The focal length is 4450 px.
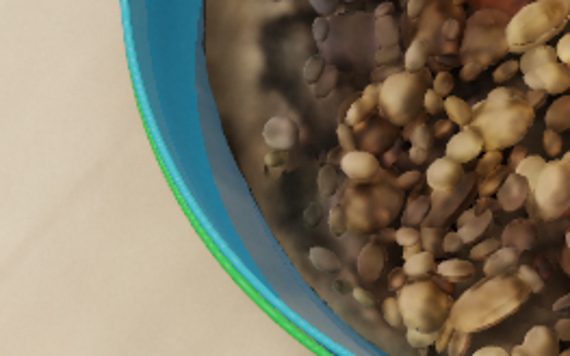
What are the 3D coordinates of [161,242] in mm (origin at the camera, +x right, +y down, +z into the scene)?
(-16, 8, 590)

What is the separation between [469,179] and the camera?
562mm

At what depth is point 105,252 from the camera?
589mm

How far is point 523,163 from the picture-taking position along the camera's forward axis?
56.1 centimetres

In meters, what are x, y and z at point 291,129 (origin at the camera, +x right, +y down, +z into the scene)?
(0.001, -0.006, 0.565)

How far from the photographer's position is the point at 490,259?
0.557 meters

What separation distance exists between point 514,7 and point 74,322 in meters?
0.072

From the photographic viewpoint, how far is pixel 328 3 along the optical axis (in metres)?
0.567

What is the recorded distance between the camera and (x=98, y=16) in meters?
0.601

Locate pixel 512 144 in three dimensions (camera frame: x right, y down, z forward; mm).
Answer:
(29, -4, 561)

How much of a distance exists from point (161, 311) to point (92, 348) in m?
0.010

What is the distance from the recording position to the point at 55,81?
597mm

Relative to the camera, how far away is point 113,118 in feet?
1.954

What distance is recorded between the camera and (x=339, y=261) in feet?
1.846
